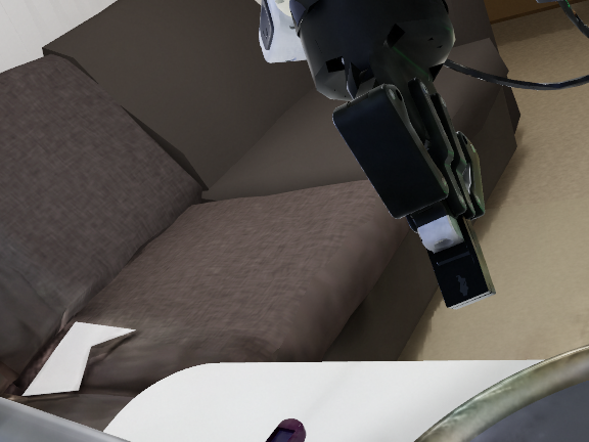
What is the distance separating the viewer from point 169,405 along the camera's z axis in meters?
0.853

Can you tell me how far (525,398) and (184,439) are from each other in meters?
0.607

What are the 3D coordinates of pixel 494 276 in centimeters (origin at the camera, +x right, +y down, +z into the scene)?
(48.0, 13.4, 218.1)

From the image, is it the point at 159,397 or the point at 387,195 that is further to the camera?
the point at 159,397

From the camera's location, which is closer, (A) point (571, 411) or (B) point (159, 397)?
(A) point (571, 411)

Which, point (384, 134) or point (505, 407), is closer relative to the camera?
point (505, 407)

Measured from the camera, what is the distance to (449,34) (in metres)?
0.448

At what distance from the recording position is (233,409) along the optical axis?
80.3 cm

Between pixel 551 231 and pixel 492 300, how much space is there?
0.284 m

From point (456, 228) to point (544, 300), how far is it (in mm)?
1679

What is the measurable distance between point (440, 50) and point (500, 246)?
1.893m

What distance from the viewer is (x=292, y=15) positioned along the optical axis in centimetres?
46.9

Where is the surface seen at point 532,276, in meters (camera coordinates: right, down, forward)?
(0.554, 0.130, 2.116)

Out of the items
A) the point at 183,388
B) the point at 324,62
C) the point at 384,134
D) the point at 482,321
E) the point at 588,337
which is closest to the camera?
the point at 384,134

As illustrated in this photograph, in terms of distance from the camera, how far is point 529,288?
208.1 centimetres

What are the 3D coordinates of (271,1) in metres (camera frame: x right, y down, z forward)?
(-0.012, -0.119, 0.488)

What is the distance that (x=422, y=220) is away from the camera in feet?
1.373

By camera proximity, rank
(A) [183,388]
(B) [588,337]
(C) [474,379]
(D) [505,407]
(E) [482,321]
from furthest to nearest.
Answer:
(E) [482,321], (B) [588,337], (A) [183,388], (C) [474,379], (D) [505,407]

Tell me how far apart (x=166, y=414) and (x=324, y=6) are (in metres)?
0.508

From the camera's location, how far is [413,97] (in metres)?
0.430

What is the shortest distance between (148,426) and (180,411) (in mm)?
33

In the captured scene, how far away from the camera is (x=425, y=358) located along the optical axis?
2007 millimetres

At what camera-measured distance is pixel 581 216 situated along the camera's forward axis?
2.258 metres
